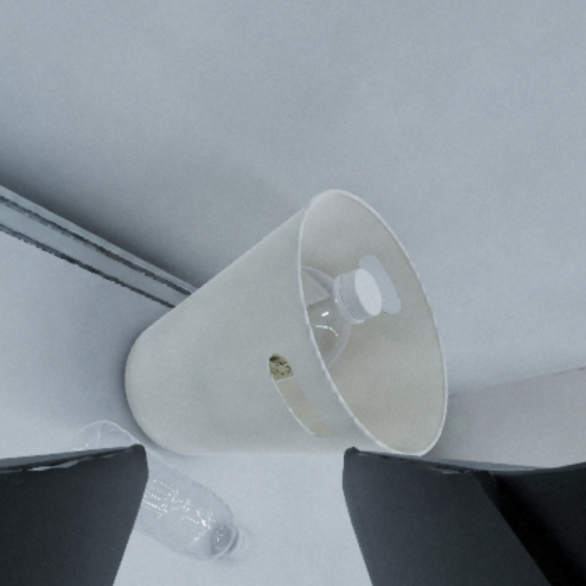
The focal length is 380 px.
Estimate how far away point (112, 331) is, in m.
0.389
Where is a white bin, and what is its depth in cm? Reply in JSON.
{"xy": [201, 380], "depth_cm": 28.0}
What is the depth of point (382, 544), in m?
0.080
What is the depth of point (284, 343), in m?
0.213
